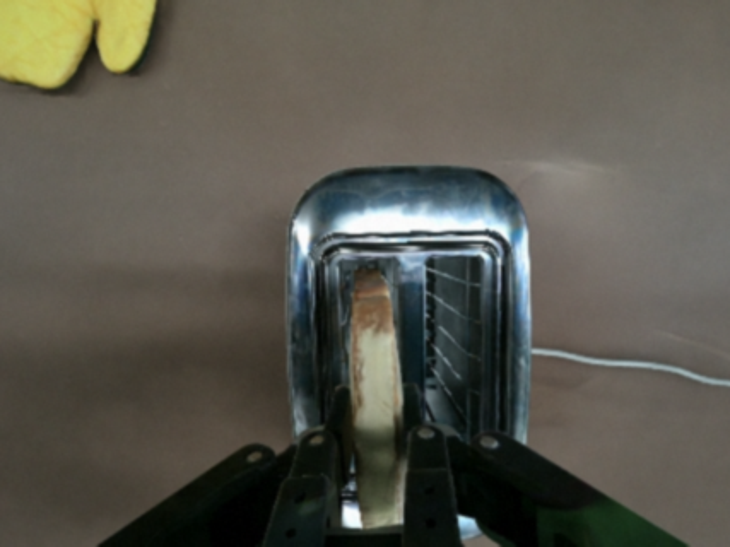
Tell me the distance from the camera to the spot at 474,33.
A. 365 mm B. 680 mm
A
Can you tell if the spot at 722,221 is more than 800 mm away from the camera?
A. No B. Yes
A
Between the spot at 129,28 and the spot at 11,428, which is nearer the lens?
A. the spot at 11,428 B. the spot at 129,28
B
